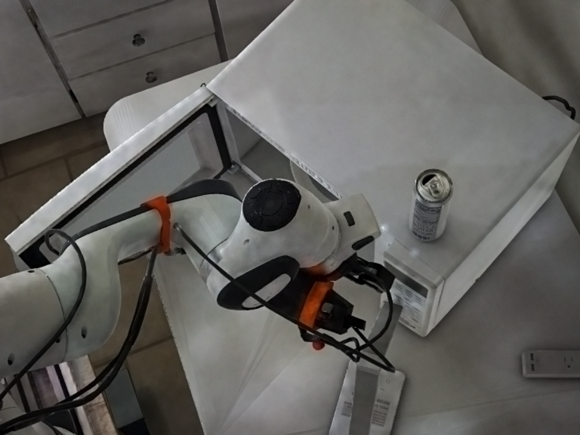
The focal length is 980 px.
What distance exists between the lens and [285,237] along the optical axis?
3.815 feet

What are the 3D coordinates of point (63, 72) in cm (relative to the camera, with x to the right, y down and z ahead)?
(-59.7, -38.2, 257.9)

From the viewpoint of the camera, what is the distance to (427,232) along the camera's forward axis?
1.502 meters

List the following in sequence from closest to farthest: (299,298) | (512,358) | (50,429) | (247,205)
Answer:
(247,205)
(299,298)
(50,429)
(512,358)

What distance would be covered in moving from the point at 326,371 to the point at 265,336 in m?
0.132

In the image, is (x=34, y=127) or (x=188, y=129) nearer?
(x=188, y=129)

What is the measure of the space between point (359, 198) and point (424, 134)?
0.369 m

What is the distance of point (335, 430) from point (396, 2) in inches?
29.93

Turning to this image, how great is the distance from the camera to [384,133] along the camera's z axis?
1621mm

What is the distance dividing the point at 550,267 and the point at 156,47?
4.123 feet

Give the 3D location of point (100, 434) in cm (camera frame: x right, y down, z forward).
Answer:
(-34.1, 39.2, 176.4)

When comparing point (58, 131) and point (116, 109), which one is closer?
point (116, 109)

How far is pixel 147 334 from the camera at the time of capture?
8.580 ft

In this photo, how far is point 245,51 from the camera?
1.697 m

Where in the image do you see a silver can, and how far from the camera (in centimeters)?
[433, 226], 147.8 centimeters

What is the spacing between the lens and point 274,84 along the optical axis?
166.8 centimetres

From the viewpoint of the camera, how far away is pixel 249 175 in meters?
1.927

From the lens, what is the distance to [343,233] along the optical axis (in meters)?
1.271

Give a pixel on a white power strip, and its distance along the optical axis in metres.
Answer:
(565, 366), 1.734 metres
